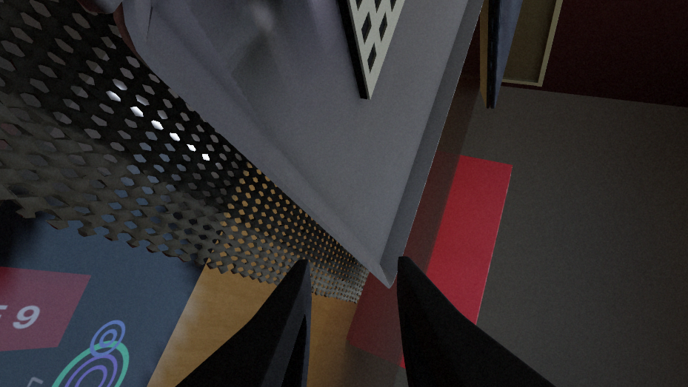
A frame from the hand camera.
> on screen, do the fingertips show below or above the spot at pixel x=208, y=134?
below
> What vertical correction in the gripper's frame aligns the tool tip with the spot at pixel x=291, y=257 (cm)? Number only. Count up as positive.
-3.6
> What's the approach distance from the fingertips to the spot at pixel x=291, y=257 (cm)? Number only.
4.7
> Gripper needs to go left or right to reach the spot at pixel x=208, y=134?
left
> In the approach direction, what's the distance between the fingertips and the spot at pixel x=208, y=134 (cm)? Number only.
1.8
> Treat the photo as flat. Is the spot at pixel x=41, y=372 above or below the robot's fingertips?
below
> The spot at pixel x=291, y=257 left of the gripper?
yes
